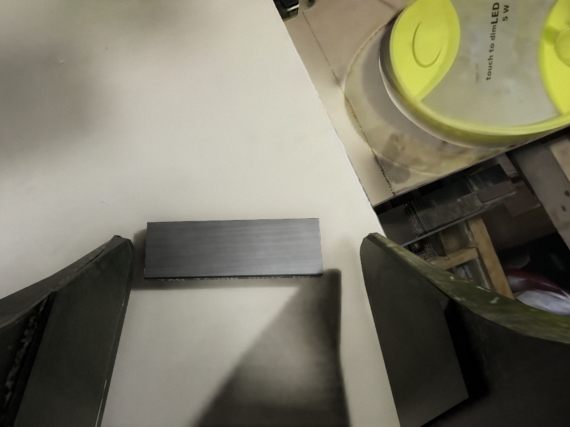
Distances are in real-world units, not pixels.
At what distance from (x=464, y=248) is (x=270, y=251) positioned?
43.6 cm

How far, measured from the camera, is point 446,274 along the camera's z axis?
0.10m

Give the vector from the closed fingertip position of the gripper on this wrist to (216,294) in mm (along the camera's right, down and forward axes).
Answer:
(-13, 26, 16)

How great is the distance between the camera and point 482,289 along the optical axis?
0.09 metres

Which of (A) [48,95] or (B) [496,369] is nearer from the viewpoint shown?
(B) [496,369]

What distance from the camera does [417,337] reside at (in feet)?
0.34

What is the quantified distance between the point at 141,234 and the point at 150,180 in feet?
0.08

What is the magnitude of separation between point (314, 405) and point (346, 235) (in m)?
0.07

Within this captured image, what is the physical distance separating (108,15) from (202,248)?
13.1 cm

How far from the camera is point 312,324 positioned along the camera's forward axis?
15.6cm

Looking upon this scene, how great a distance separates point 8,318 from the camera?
3.01 inches

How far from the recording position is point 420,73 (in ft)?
0.99

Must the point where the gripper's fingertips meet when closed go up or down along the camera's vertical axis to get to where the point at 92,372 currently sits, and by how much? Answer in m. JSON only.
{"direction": "down", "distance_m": 0.038}

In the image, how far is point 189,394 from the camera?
0.477 ft

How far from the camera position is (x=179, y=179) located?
0.17 meters

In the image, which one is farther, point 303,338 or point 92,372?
point 303,338

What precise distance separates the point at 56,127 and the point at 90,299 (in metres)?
0.10

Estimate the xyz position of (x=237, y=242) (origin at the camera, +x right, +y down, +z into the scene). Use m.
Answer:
(-0.019, 0.012, 0.156)

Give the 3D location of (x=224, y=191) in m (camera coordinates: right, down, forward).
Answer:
(-0.026, -0.010, 0.168)

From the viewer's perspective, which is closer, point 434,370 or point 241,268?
point 434,370

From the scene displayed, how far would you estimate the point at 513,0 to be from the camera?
0.32m

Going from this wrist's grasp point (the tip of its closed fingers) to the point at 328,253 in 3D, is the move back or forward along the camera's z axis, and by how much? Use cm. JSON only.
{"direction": "forward", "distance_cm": 2.4}

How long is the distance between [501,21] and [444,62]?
5.7 cm

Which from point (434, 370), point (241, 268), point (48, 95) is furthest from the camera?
point (48, 95)

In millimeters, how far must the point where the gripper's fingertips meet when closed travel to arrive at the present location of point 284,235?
23

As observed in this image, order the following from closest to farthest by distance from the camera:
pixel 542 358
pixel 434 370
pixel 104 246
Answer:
pixel 542 358
pixel 434 370
pixel 104 246

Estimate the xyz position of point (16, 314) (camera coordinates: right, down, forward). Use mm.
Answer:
(-56, 21, 78)
